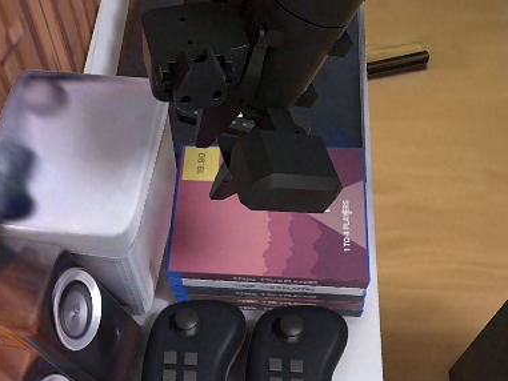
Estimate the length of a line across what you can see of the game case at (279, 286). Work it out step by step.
Real span ≈ 16.7 cm
Endpoints: (166, 281), (365, 291)
Span in the image = √((365 - 166)² + (291 - 281)²) = 199 px
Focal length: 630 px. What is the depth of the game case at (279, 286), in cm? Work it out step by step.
Depth = focal length · real span / span in the image = 630 · 16.7 / 199 = 52.9 cm
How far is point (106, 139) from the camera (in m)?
0.49
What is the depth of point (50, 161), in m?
0.49
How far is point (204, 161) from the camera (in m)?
0.57
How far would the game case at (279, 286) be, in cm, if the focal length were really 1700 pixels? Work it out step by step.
Depth = focal length · real span / span in the image = 1700 · 16.7 / 199 = 142.7 cm
